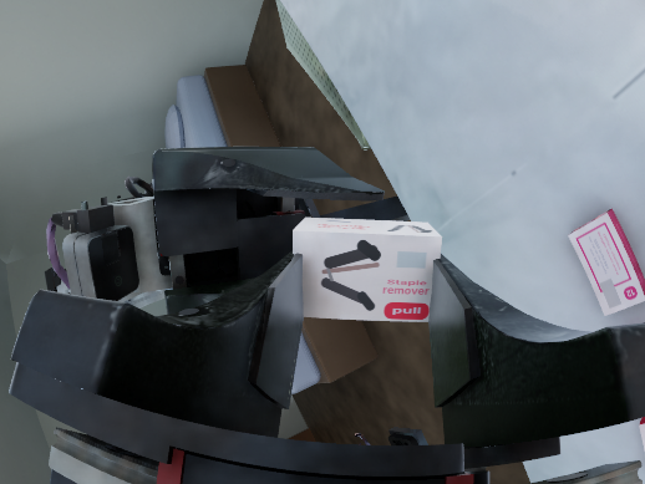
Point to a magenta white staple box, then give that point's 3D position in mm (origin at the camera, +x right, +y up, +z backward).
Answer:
(608, 271), at (192, -21, -174)

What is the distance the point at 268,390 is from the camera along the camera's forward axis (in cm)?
9.2

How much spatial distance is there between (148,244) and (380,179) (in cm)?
117.8

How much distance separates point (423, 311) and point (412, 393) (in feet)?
5.14

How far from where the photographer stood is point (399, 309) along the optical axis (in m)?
0.14

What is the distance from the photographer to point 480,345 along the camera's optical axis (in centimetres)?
7.7

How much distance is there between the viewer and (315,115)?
1.57 metres

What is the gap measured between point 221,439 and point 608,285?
0.826 ft

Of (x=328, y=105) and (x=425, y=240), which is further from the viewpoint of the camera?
(x=328, y=105)

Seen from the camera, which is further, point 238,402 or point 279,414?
point 279,414

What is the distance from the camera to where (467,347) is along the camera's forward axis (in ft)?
0.26

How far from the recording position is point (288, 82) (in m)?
1.72

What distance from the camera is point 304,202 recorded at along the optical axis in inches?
21.31

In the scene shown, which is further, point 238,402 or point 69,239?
point 69,239

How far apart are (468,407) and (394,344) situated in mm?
1522

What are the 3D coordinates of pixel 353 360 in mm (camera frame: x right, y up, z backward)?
(144, -577, -1599)

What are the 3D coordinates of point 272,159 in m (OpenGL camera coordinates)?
(-0.027, 0.044, -0.180)

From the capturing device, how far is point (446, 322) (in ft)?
0.34
